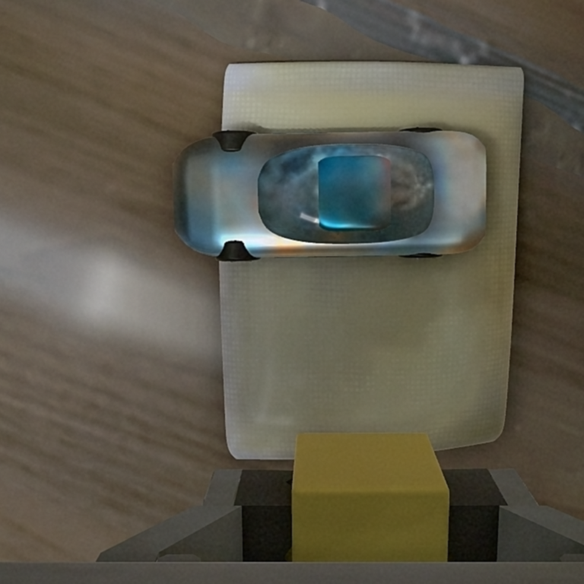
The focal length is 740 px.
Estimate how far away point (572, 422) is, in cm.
21.3
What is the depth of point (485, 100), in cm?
18.8
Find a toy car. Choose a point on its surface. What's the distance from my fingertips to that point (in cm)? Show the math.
Where the fingertips would meet: at (362, 503), depth ~ 13.6 cm
Toy car: at (256, 218), depth ~ 17.8 cm
Forward = object depth - fingertip depth = 17.8 - 13.6 = 4.2 cm
Right of the fingertips ~ -2.3 cm
Down from the fingertips ~ -5.7 cm
Straight-line distance = sqrt(forward**2 + right**2 + down**2) = sqrt(4.2**2 + (-2.3)**2 + (-5.7)**2) = 7.4 cm
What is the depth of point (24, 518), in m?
0.217
